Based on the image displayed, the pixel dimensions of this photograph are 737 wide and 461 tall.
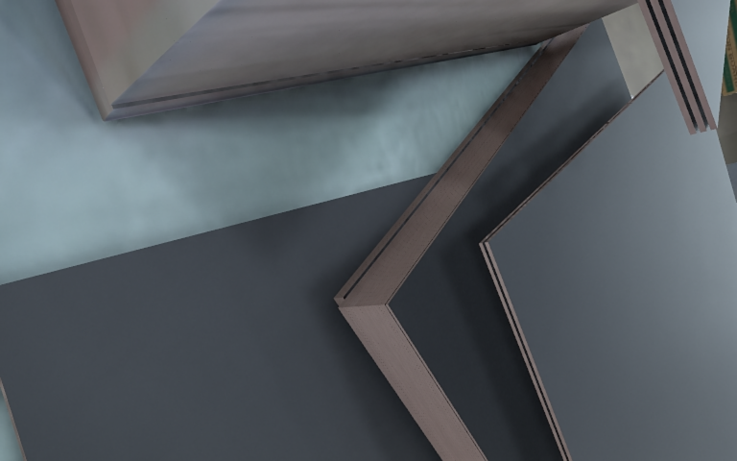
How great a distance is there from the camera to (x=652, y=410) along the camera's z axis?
264 millimetres

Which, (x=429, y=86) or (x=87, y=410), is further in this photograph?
(x=429, y=86)

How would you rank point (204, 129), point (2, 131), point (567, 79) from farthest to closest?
point (567, 79) → point (204, 129) → point (2, 131)

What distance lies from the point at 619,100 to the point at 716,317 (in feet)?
0.66

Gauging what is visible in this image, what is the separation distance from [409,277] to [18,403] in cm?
15.0

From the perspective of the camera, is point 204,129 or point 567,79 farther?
point 567,79

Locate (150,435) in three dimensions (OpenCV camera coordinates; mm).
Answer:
(-77, 72, 190)

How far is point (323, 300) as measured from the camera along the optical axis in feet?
0.84

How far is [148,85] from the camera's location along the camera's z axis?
6.92 inches

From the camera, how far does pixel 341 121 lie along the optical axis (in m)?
0.29

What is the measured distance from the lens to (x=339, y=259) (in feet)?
0.87

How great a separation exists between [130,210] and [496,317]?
0.19m

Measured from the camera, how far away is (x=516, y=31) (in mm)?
338

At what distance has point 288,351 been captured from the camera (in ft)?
0.78

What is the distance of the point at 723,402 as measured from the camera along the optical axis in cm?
35.2

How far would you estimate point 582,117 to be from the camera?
0.41 metres

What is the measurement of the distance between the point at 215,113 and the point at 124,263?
7.7 centimetres

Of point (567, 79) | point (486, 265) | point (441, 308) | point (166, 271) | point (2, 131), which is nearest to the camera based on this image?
point (2, 131)

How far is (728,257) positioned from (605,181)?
233mm

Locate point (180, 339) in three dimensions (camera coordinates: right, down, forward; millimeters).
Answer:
(-70, 41, 203)

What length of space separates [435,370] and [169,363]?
0.11 m

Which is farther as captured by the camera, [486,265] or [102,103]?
[486,265]

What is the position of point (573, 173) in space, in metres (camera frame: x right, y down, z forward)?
(0.091, -0.025, 0.241)
